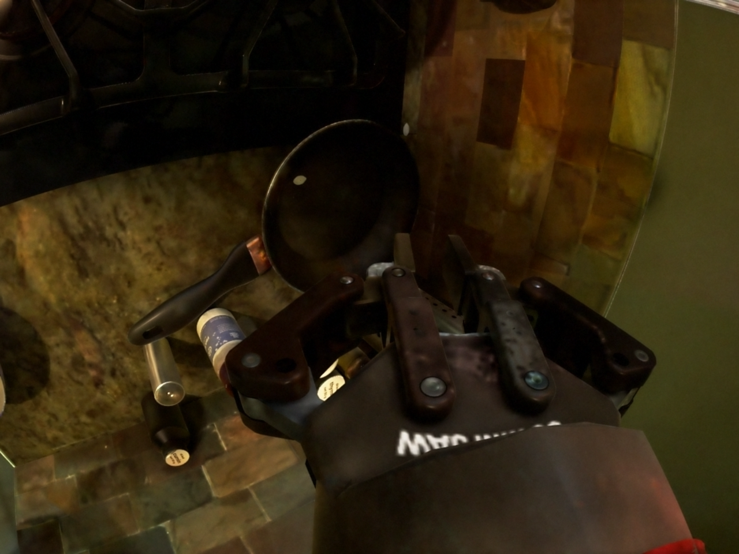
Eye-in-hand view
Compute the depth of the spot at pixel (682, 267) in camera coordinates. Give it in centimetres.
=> 23.5
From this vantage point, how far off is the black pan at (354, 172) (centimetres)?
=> 39.6
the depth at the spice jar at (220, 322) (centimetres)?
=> 34.3
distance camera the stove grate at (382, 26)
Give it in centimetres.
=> 28.4
